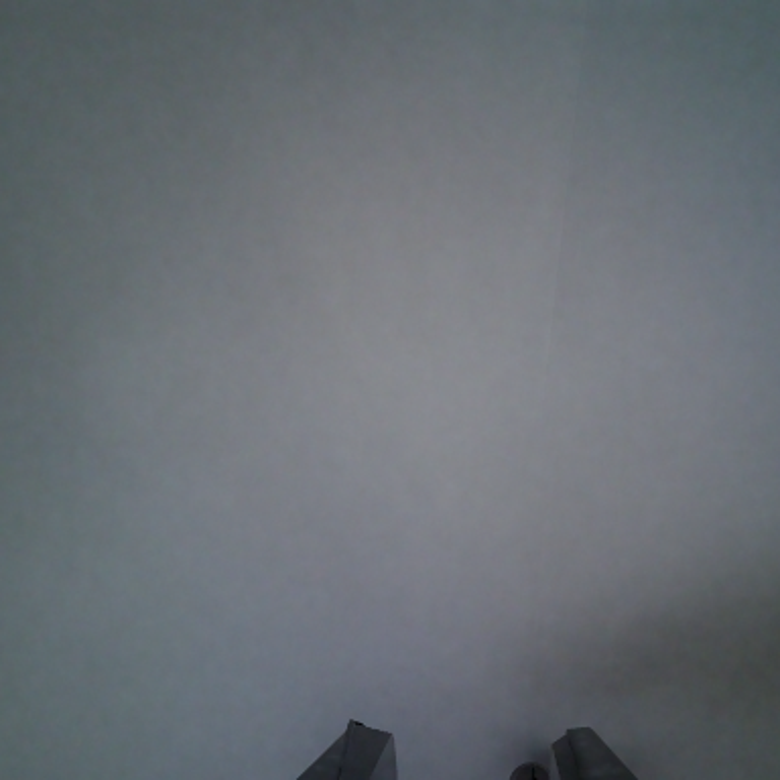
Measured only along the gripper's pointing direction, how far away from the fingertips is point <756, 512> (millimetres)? 11
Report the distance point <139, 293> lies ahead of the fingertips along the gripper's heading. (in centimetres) 1.2
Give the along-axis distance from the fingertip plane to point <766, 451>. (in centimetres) 1.1
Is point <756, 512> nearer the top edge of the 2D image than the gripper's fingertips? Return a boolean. true
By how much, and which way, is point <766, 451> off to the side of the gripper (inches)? 1.2 to the right
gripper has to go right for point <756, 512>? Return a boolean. true
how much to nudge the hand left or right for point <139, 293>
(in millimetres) 29 to the left
